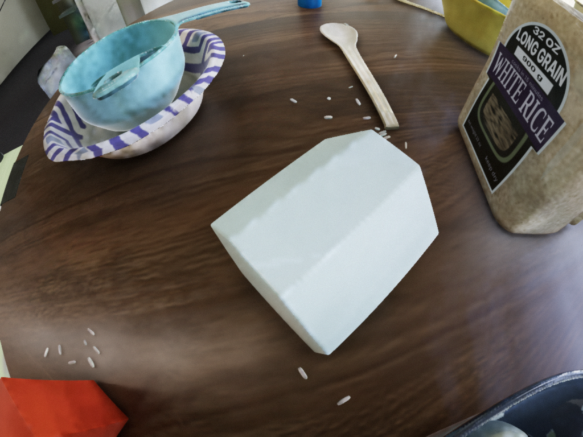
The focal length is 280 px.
> Say which is nearer to the lens: the teal measuring cup at (102,85) or the wooden spoon at (346,41).
teal measuring cup
> Say which is nearer to the lens: the spot at (399,36) or the spot at (145,131).
spot at (145,131)
> Say which is nearer to the lens: the spot at (410,338) or the spot at (210,23).
spot at (410,338)
> camera to the spot at (469,234) distance pls
[centimeters] Leave out the unit.
13.6
> Range to the spot at (450,268) (centimeters)? Leave out the unit.
12.8
> Is the spot at (178,111) less than 21 cm away from where the picture was taken? Answer yes or no.
Yes
> how far the teal measuring cup at (102,85) from the wooden spoon at (346,41)
[centimeters] Leave out the unit.
21.9
